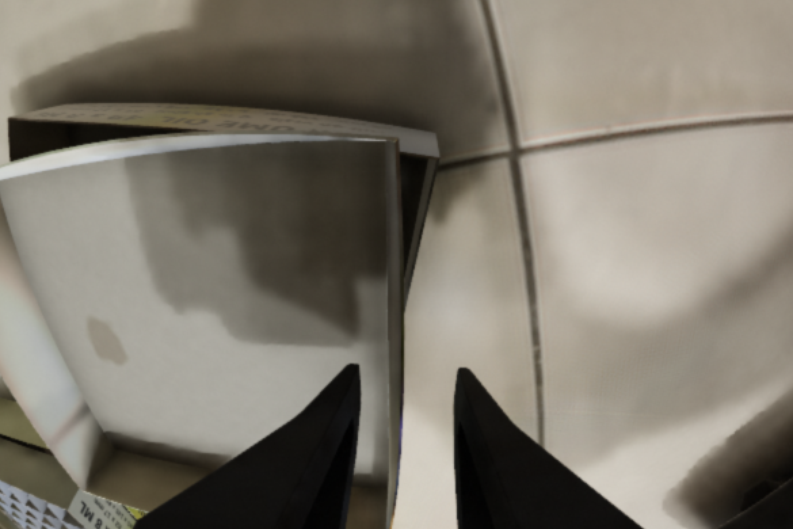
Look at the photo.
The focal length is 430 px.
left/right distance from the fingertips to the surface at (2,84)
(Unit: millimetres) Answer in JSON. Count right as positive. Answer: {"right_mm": -181}
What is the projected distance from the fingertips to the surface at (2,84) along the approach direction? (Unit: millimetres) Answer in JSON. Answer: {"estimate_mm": 50}
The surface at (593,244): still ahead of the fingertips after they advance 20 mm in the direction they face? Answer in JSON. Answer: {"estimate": true}
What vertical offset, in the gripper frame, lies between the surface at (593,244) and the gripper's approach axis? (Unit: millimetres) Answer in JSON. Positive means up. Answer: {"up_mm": 21}
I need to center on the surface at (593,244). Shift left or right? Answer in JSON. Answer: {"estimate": "right"}
